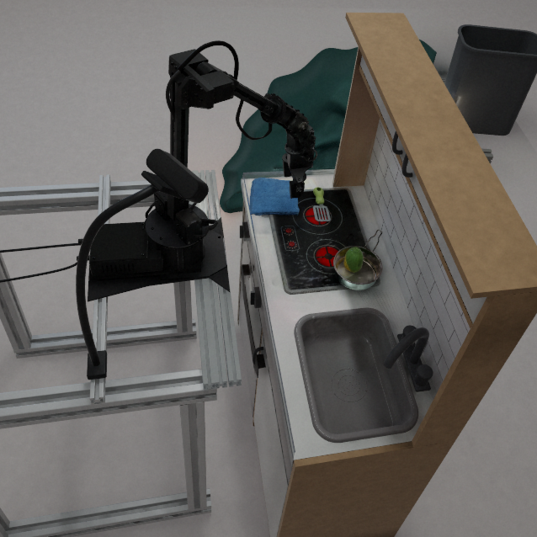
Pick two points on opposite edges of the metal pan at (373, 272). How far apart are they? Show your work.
Physical span: about 9.4 cm
Edges: (333, 260), (380, 260)
Apparent span = 380 - 333 = 47 px
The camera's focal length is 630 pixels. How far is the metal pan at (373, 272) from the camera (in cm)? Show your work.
Depth = focal length * physical span / apparent span = 630 * 9.4 / 47 = 126.0 cm
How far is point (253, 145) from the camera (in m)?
2.119
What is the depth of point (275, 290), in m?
1.191
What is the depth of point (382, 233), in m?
1.320
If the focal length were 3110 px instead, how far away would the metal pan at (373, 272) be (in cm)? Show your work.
Depth = focal length * physical span / apparent span = 3110 * 9.4 / 47 = 622.0 cm
